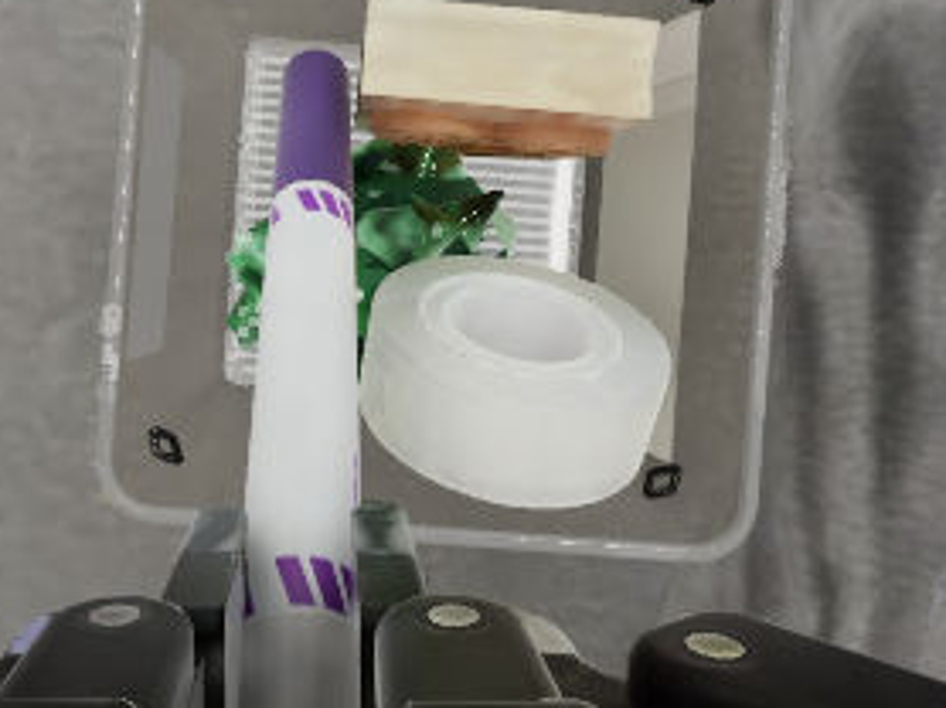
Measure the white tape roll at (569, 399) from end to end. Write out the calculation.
Physical size ≈ 4.9 cm
Edges: (368, 334), (652, 429)
Size in the image = √((652 - 368)² + (429 - 334)²) = 299 px
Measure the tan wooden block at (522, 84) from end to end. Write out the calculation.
Physical size ≈ 5.1 cm
Edges: (361, 70), (649, 95)
Size in the image = √((649 - 361)² + (95 - 70)²) = 289 px
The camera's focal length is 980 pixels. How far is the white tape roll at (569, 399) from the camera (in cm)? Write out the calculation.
Depth = focal length · physical size / size in the image = 980 · 4.9 / 299 = 16.1 cm
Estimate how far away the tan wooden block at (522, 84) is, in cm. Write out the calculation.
Depth = focal length · physical size / size in the image = 980 · 5.1 / 289 = 17.3 cm
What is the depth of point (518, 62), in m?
0.172
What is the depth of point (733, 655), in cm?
6.9
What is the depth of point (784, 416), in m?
0.225
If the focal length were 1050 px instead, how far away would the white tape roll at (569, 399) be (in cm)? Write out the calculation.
Depth = focal length · physical size / size in the image = 1050 · 4.9 / 299 = 17.2 cm
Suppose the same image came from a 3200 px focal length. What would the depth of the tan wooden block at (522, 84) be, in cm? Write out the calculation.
Depth = focal length · physical size / size in the image = 3200 · 5.1 / 289 = 56.5 cm
